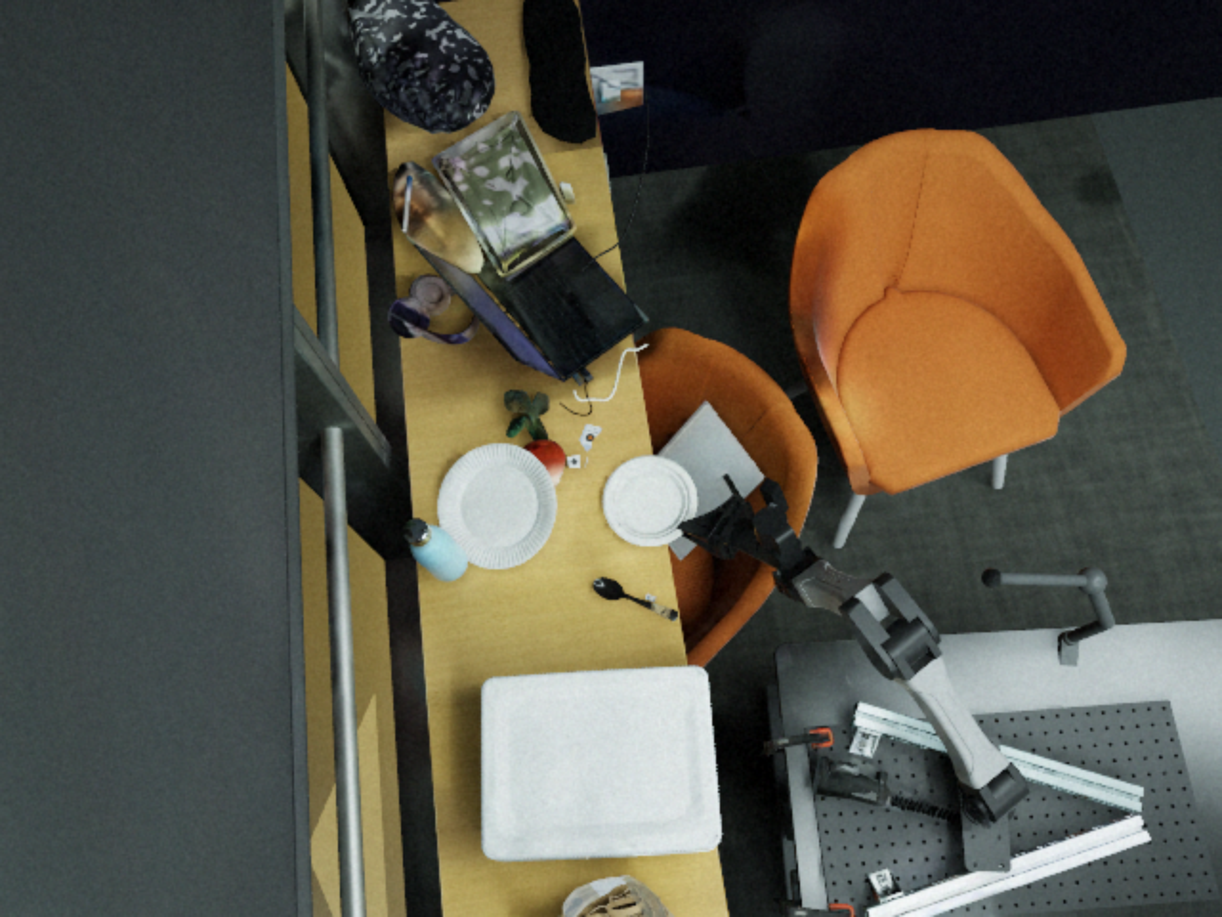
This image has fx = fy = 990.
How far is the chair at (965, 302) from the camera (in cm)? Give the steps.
Physical span: about 64.2 cm
Edge pixels: (800, 365), (1082, 259)
Apparent span = sqrt((1082 - 800)^2 + (365 - 259)^2) = 301 px
Distance = focal length * physical span / apparent span = 990 * 64.2 / 301 = 211.2 cm
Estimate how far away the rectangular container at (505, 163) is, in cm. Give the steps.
Physical span: about 20.1 cm
Edge pixels: (466, 221), (549, 171)
Apparent span = sqrt((549 - 466)^2 + (221 - 171)^2) = 97 px
Distance = focal length * physical span / apparent span = 990 * 20.1 / 97 = 205.1 cm
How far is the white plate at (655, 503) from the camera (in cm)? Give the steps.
Physical span: about 17.1 cm
Edge pixels: (603, 500), (696, 500)
Apparent span = 696 - 603 = 93 px
Distance = focal length * physical span / apparent span = 990 * 17.1 / 93 = 182.0 cm
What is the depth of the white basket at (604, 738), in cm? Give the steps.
Physical span: about 36.0 cm
Edge pixels: (481, 770), (715, 757)
Apparent span = sqrt((715 - 481)^2 + (770 - 757)^2) = 234 px
Distance = focal length * physical span / apparent span = 990 * 36.0 / 234 = 152.3 cm
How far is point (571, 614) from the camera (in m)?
1.754
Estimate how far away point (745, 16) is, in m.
2.405
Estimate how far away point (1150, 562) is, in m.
2.508
